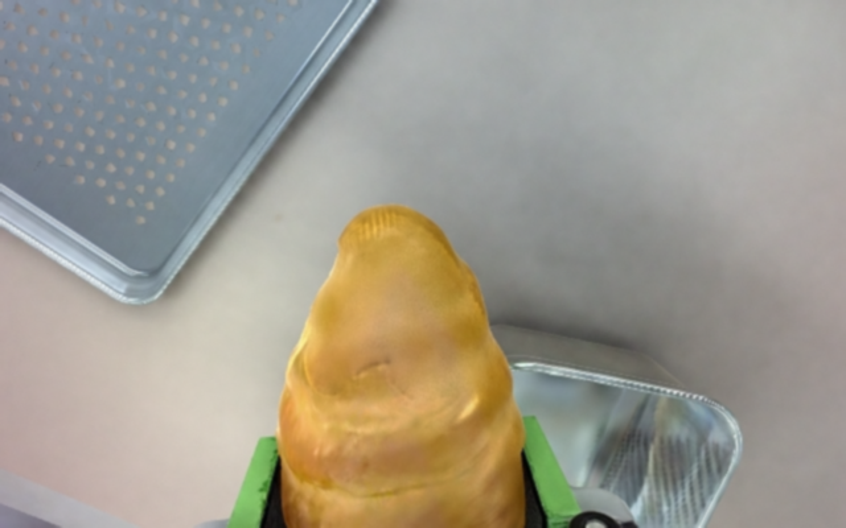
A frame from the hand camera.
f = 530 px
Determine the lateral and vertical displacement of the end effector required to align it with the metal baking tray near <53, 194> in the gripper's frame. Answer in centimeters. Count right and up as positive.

(-14.7, 5.7)

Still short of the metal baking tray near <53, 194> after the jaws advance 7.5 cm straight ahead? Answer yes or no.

Yes

